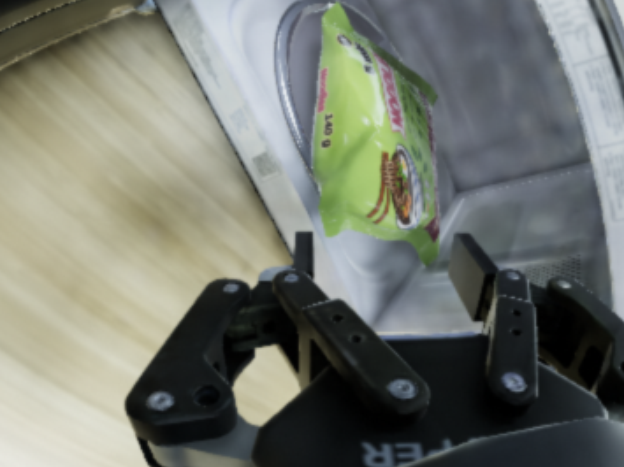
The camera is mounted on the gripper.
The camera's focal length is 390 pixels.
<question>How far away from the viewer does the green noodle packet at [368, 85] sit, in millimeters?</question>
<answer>253 mm</answer>
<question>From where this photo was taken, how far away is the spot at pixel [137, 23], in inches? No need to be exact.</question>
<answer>9 in</answer>
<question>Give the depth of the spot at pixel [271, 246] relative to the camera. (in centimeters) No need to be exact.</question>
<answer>30 cm</answer>
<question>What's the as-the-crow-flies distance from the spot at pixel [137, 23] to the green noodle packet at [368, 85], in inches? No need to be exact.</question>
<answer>7 in</answer>
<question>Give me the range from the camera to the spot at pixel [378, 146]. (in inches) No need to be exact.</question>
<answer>10 in</answer>
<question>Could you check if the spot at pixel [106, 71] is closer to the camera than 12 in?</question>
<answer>Yes</answer>
